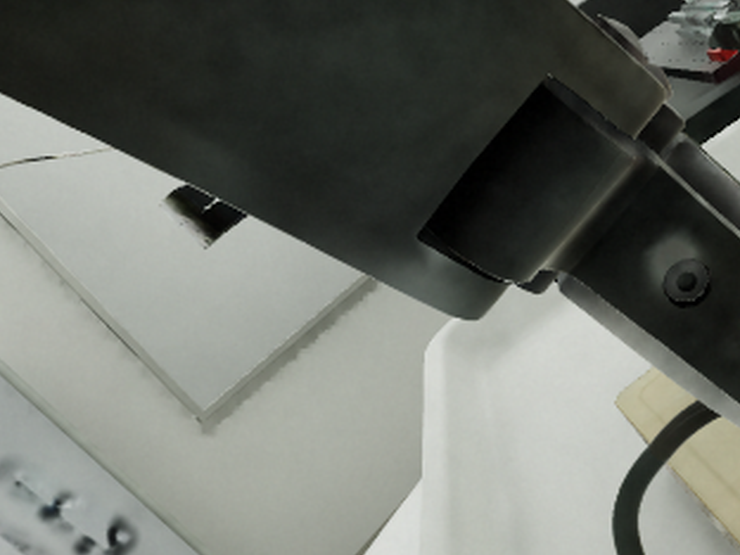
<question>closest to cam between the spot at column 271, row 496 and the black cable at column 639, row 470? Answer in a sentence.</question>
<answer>Of the spot at column 271, row 496 and the black cable at column 639, row 470, the lower depth value goes to the black cable at column 639, row 470.</answer>
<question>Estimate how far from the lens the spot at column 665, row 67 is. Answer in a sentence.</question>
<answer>The range from the camera to the spot at column 665, row 67 is 2.3 ft.</answer>
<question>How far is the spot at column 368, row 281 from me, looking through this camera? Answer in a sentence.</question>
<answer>The z-distance from the camera to the spot at column 368, row 281 is 6.5 ft.</answer>
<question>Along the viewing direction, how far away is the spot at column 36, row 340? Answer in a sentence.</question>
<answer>The camera is separated from the spot at column 36, row 340 by 5.6 ft.</answer>
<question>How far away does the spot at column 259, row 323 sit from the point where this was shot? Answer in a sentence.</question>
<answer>From the look of it, the spot at column 259, row 323 is 6.1 ft from the camera.</answer>
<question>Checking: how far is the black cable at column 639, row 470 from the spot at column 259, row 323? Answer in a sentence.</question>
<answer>The distance from the black cable at column 639, row 470 to the spot at column 259, row 323 is 5.8 ft.</answer>
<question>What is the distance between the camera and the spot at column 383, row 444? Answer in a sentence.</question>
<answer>Relative to the camera, the spot at column 383, row 444 sits at a depth of 6.4 ft.</answer>
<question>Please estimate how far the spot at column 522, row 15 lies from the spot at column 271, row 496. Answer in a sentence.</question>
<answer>The actual distance between the spot at column 522, row 15 and the spot at column 271, row 496 is close to 6.1 ft.</answer>
